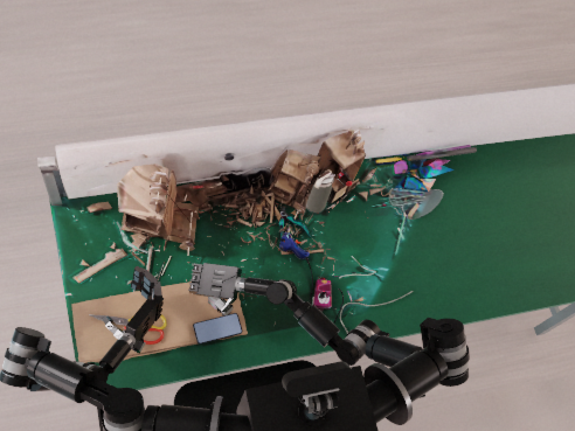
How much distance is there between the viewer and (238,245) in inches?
101.43

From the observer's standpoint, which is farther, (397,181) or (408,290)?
(397,181)

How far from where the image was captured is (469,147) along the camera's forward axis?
9.479ft

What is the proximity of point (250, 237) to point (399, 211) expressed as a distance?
570 millimetres

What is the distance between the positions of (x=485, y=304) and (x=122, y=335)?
1.28m

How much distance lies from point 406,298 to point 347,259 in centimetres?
24.8

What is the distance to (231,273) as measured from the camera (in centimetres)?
227.4

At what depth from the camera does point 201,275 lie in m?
2.30

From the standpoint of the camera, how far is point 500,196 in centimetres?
281.3

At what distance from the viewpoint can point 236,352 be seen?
2413 mm

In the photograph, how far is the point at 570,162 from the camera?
292.6cm

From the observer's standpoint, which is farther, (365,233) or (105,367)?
(365,233)

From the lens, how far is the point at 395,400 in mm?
1786

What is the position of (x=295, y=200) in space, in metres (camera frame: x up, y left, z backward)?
(0.056, -0.028, -2.672)

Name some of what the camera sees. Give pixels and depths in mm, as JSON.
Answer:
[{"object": "brown cardboard model", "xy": [171, 221], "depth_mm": 2519}]

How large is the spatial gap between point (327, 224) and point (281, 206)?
0.18 meters

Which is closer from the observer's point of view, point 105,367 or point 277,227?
point 105,367

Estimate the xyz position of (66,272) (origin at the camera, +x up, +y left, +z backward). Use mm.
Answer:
(-192, 743, -2449)
